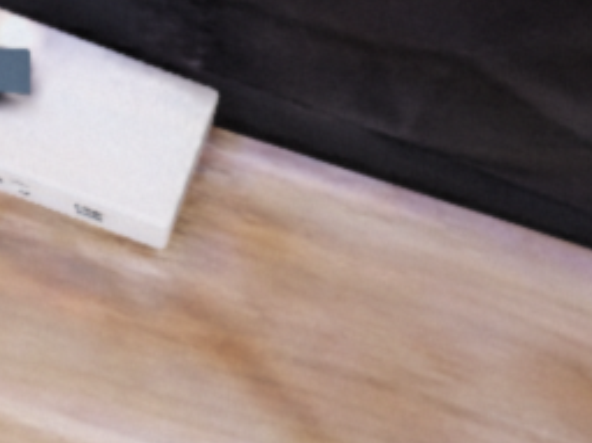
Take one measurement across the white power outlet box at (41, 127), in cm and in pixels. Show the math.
True size: about 7.8 cm
Opposite edges: (16, 194), (76, 37)
Apparent size = sqrt((76 - 16)^2 + (194 - 37)^2) = 168 px
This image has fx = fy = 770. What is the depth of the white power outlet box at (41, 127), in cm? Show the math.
Depth = focal length * true size / apparent size = 770 * 7.8 / 168 = 35.8 cm
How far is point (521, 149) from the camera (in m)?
0.383
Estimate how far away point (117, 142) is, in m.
0.346
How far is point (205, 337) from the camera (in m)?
0.386
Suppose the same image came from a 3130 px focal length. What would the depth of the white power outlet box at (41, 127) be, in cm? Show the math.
Depth = focal length * true size / apparent size = 3130 * 7.8 / 168 = 145.3 cm
